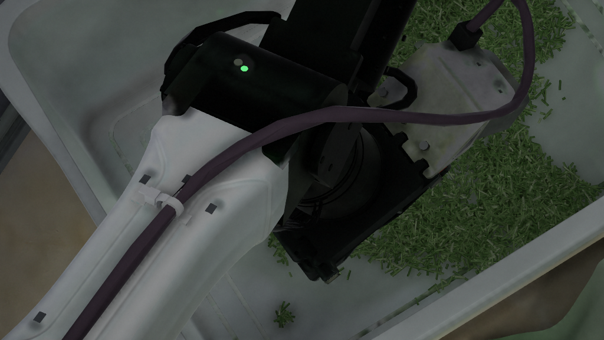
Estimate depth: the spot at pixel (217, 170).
Approx. 78.1 centimeters
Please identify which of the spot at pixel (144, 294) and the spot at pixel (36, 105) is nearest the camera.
The spot at pixel (144, 294)
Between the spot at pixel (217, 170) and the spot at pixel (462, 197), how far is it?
Approx. 42.3 centimeters
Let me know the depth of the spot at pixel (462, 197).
Approx. 117.8 centimeters
